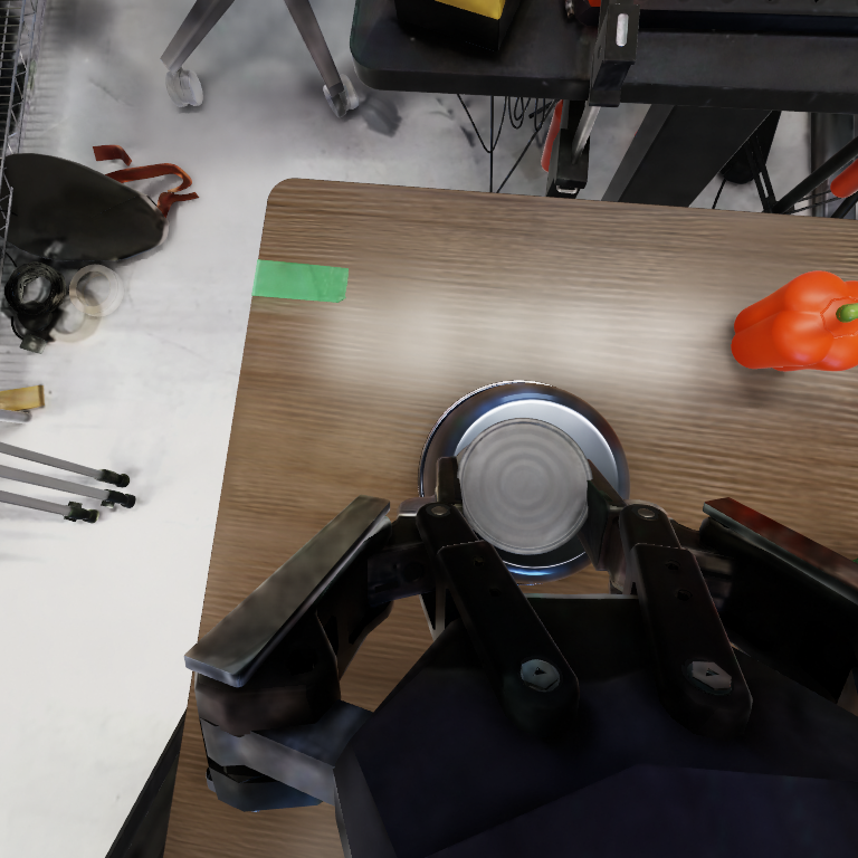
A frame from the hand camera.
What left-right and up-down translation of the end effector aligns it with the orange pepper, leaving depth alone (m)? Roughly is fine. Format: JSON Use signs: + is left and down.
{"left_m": -0.14, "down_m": -0.05}
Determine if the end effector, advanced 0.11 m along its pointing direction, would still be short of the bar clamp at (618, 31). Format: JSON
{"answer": true}
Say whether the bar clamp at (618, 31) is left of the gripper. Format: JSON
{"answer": false}
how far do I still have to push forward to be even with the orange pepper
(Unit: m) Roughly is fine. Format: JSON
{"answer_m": 0.07}
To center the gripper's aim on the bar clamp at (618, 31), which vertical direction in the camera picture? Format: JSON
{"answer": "up"}
